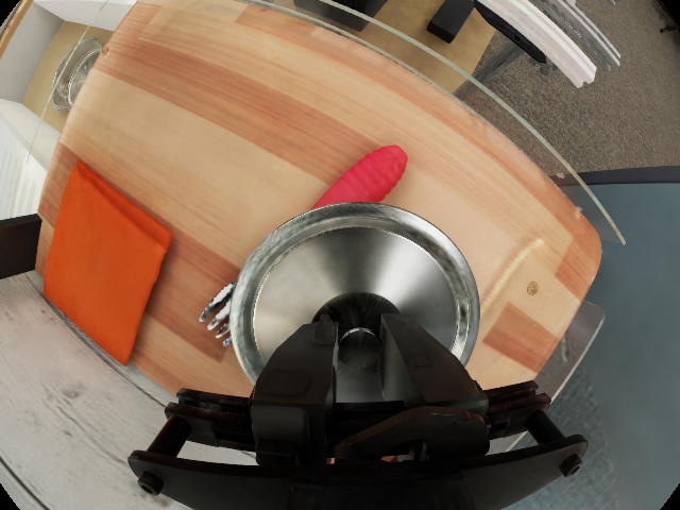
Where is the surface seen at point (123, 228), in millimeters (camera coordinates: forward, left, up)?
(127, 122, 15)

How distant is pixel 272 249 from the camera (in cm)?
9.3

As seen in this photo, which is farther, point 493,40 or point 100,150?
point 493,40

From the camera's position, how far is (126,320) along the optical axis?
0.444 ft

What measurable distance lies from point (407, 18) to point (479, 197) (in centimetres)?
54.0

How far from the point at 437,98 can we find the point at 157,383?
24.4cm

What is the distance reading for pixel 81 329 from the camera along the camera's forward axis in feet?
0.45

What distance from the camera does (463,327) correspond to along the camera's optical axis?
0.329 ft

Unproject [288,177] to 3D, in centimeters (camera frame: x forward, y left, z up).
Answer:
(13.2, 2.5, 3.7)

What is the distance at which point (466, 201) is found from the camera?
134 mm

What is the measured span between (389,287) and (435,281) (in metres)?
0.02

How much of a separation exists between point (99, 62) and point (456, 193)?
10.04 inches

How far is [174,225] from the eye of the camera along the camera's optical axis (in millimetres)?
134

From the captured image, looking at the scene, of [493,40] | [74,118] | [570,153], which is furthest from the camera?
[570,153]

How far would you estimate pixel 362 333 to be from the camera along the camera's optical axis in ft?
0.29

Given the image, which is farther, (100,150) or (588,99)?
(588,99)

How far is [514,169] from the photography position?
0.432 ft

